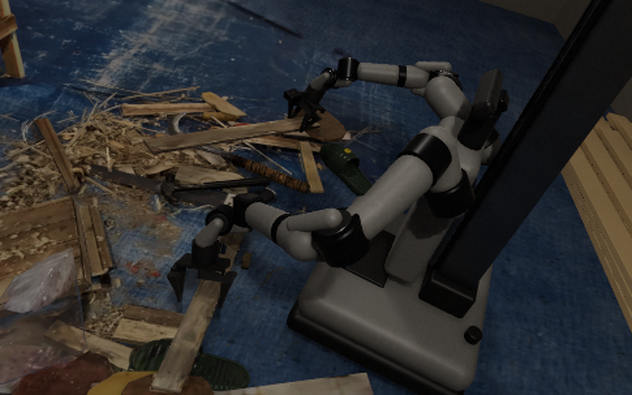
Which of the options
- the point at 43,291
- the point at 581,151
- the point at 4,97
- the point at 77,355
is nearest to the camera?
the point at 43,291

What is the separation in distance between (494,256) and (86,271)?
3.239 ft

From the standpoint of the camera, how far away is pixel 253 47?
2427 mm

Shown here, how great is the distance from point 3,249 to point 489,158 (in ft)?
3.874

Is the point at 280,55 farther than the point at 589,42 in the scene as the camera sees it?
Yes

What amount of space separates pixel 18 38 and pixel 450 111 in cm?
178.3

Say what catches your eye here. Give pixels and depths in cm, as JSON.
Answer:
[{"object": "black handled hammer", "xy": [256, 181], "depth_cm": 168.1}, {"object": "clear plastic bag", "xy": [38, 312], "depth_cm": 103.5}]

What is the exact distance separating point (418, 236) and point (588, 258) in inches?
43.64

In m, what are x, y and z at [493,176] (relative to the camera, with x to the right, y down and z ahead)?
(0.382, -0.045, 1.034)

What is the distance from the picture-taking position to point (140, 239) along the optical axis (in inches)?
57.45

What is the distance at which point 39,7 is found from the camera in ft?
7.273

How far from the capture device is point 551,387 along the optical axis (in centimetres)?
141.6

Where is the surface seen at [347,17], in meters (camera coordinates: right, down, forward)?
(0.195, -1.110, 2.984)

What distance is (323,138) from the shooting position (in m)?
1.574

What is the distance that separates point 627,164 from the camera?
7.182ft

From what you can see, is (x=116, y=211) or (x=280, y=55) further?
(x=280, y=55)

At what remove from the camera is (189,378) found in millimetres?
1096

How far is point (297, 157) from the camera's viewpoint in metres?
1.899
